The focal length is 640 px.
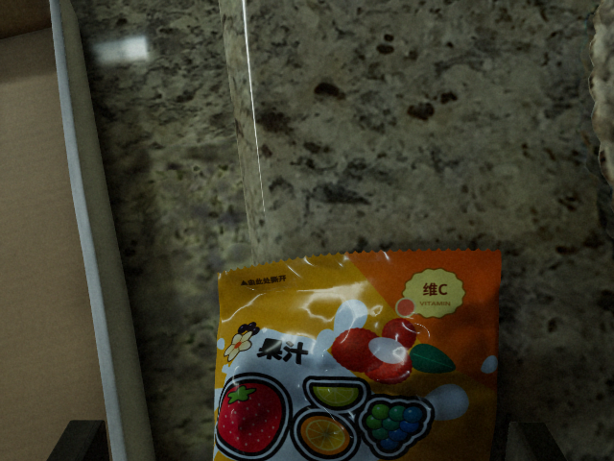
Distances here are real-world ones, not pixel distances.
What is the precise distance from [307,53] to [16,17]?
0.231m

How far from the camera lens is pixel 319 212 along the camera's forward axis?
221mm

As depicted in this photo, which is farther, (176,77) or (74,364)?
(176,77)

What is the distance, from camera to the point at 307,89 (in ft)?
0.788

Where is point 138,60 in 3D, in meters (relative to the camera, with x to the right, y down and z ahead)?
(-0.102, -0.103, 0.389)

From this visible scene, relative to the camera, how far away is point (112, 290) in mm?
309

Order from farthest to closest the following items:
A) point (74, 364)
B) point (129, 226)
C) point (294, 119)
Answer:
point (129, 226) → point (74, 364) → point (294, 119)

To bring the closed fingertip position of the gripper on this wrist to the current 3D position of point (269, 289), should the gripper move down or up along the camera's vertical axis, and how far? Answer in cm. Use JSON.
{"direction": "up", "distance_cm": 2.7}

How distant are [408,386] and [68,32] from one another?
28.9 centimetres

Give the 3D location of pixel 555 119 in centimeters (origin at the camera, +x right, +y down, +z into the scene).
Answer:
(9.0, -4.0, 23.2)

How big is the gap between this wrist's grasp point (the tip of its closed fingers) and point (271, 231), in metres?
0.082

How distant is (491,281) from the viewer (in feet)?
0.609

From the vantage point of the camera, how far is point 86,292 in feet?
1.097

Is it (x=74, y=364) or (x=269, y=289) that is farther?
(x=74, y=364)

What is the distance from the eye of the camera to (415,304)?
187 mm

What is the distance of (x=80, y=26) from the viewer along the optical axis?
0.401 metres

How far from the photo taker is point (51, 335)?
32.6 cm

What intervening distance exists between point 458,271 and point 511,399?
1.73 inches

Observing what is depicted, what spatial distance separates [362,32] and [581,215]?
0.349 feet

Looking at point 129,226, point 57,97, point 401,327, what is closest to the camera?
point 401,327

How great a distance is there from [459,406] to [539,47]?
0.141 metres

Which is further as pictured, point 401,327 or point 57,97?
point 57,97

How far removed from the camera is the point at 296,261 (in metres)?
0.207

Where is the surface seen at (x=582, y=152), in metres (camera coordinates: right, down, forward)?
(0.097, -0.028, 0.227)

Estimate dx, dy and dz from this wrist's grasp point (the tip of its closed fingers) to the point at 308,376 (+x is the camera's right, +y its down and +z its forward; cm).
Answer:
(0.0, -0.3, 3.6)

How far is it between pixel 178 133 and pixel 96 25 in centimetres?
9.8

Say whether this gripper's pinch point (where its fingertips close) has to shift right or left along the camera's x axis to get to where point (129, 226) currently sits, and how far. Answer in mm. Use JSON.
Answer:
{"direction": "left", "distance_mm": 96}
